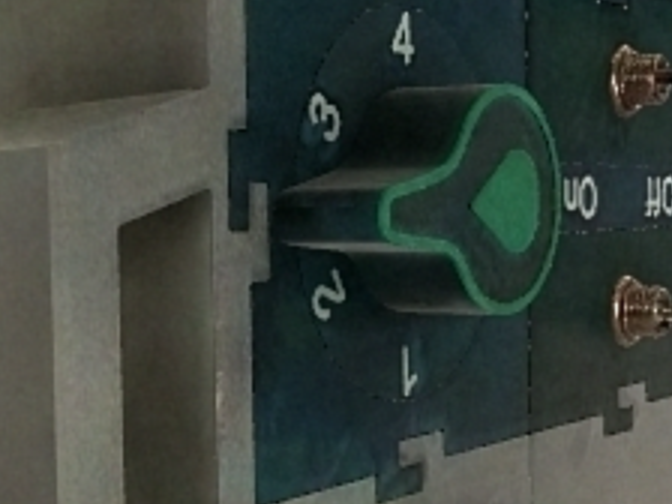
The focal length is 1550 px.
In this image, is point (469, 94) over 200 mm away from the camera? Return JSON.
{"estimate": true}
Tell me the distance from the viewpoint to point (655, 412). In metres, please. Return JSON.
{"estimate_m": 0.396}
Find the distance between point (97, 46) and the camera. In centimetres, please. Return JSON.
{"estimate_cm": 25.8}
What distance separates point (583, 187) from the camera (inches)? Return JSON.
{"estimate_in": 14.2}
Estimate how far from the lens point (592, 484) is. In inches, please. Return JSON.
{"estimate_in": 14.4}
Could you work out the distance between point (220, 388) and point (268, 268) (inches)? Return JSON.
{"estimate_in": 0.9}
